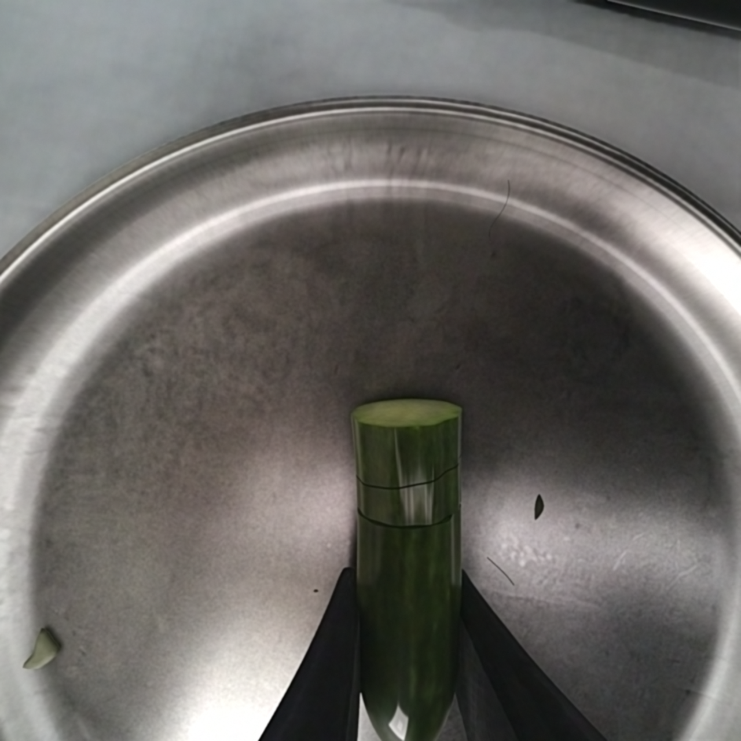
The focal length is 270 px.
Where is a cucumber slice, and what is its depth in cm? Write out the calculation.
Position in the image: (388, 440)
Edges: (354, 446), (460, 438)
Size in the image = √((460 − 354)² + (446 − 438)²) = 106 px
Actual size ≈ 2.4 cm
Distance from the camera = focal length × actual size ÷ size in the image = 270 × 2.4 ÷ 106 = 6.1 cm
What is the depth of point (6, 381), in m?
0.072
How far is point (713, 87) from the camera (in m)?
0.085
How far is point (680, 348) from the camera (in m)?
0.082
